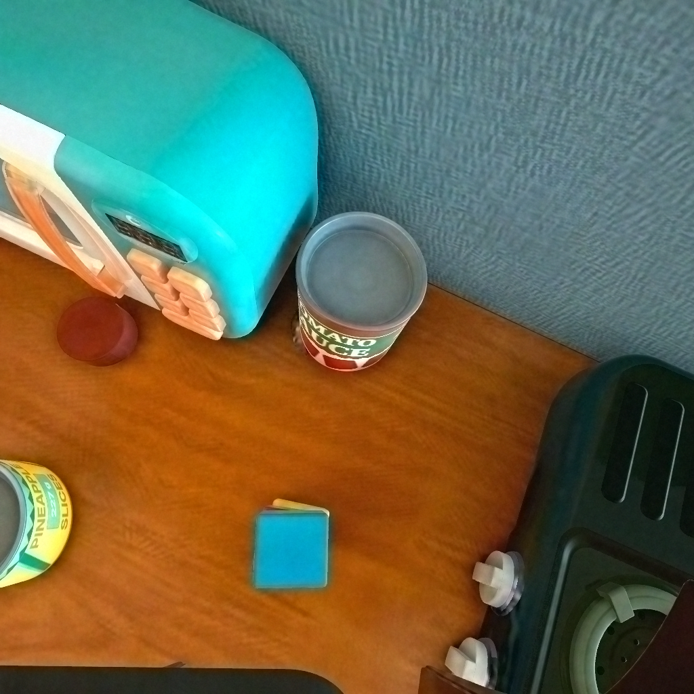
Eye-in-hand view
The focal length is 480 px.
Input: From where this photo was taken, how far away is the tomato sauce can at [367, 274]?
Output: 260 mm
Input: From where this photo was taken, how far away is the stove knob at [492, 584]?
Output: 261 mm
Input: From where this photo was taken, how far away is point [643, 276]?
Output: 251 mm
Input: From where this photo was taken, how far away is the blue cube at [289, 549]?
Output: 203 mm
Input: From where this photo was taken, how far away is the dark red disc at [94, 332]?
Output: 290 mm
